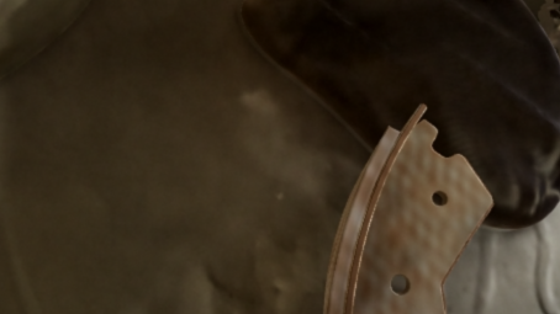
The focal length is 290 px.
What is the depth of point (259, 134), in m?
0.12
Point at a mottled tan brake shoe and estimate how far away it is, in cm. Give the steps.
Position in the image: (384, 232)
Edges: (328, 266), (445, 300)
Apparent size = √((445 − 328)² + (300 − 266)²) = 122 px
Real size ≈ 3.4 cm
Depth = focal length × real size ÷ apparent size = 290 × 3.4 ÷ 122 = 8.1 cm
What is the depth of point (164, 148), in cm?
12.1
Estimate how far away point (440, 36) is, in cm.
11.6
